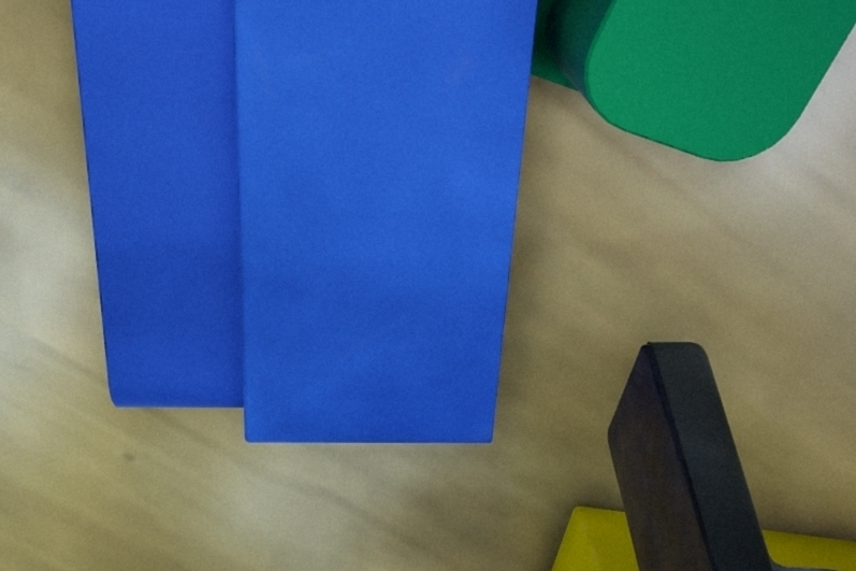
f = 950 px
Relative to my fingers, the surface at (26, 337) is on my left.
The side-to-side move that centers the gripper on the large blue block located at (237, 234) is 8 mm to the left.
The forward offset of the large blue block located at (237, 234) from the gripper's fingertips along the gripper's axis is 6 mm.
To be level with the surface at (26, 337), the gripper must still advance 22 mm.
